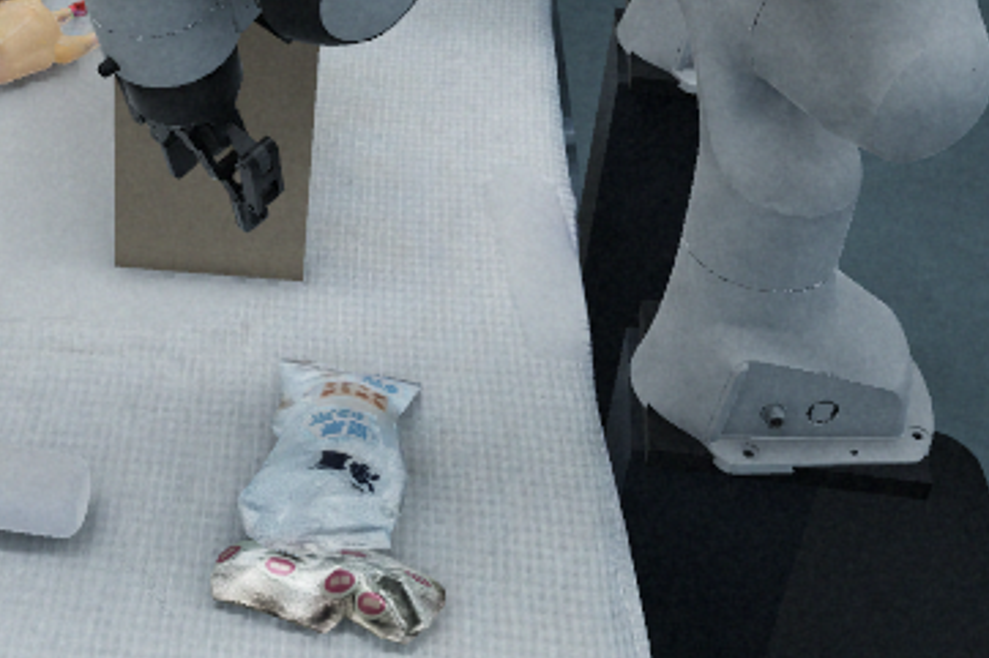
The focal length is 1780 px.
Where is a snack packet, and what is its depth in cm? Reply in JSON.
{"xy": [361, 490], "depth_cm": 123.3}
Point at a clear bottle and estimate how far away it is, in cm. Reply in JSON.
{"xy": [23, 487], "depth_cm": 120.0}
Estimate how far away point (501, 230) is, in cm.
152.2
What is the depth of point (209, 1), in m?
1.029
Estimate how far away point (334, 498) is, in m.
1.224
